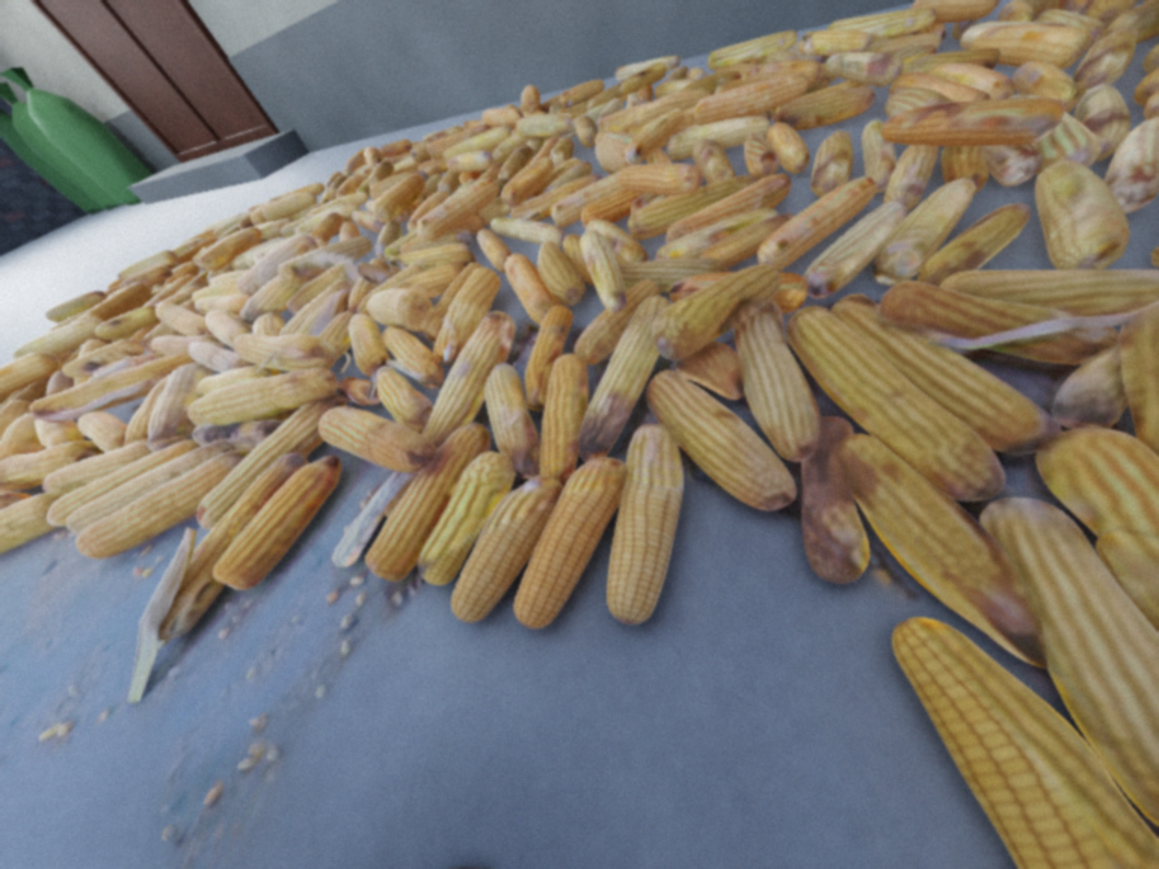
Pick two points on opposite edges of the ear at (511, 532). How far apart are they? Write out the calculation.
True size ≈ 12.8 cm
Edge pixels: (467, 622), (540, 475)
Apparent size = √((540 − 467)² + (622 − 475)²) = 164 px
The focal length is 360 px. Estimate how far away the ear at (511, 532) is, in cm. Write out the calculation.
Depth = focal length × true size / apparent size = 360 × 12.8 / 164 = 28.1 cm
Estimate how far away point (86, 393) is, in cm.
62.2
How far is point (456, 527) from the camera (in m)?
0.321
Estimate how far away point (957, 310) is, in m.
0.303
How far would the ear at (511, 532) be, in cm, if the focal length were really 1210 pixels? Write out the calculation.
Depth = focal length × true size / apparent size = 1210 × 12.8 / 164 = 94.4 cm
